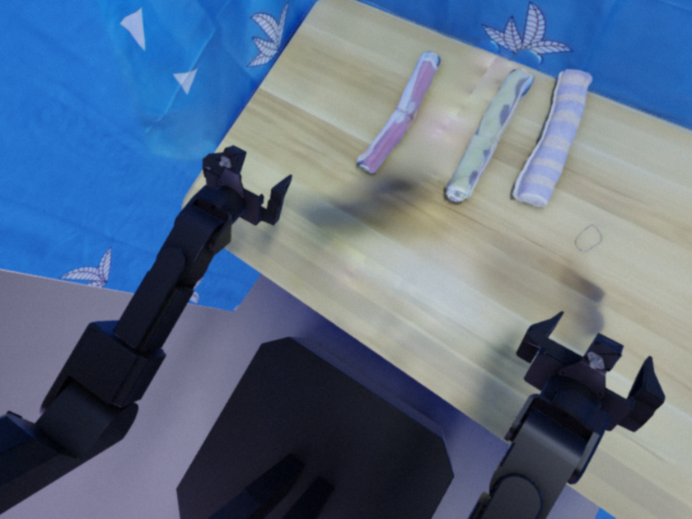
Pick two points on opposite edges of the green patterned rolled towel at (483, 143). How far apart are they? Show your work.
Real size ≈ 26.6 cm
Endpoints: (452, 200), (524, 69)
Size in the image = √((524 - 452)² + (200 - 69)²) = 149 px
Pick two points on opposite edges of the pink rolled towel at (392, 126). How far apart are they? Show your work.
Real size ≈ 26.1 cm
Endpoints: (366, 170), (437, 54)
Size in the image = √((437 - 366)² + (170 - 54)²) = 136 px
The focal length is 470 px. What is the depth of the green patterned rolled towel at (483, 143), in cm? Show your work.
Depth = focal length × real size / size in the image = 470 × 26.6 / 149 = 83.9 cm
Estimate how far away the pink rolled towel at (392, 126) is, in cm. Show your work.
Depth = focal length × real size / size in the image = 470 × 26.1 / 136 = 90.2 cm
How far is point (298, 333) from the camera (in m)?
1.63
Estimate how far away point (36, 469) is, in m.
0.52
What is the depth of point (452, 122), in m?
0.90
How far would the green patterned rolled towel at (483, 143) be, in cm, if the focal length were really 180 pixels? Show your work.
Depth = focal length × real size / size in the image = 180 × 26.6 / 149 = 32.1 cm
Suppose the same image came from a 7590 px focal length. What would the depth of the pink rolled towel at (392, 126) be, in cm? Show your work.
Depth = focal length × real size / size in the image = 7590 × 26.1 / 136 = 1456.6 cm
